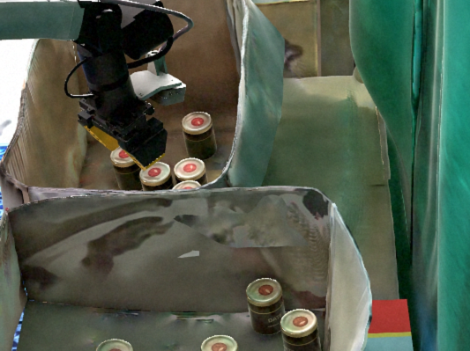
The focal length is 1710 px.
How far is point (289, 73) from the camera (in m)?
2.894
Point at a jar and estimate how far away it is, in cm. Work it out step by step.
Location: (262, 318)
Edge pixels: (262, 279), (269, 334)
Size in pixels = sqrt((269 - 262)^2 + (334 - 279)^2) = 55 px
True size: about 7.6 cm
Depth = focal length * true size / size in pixels = 1710 * 7.6 / 55 = 236.3 cm
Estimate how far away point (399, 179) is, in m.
2.714
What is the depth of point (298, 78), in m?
2.881
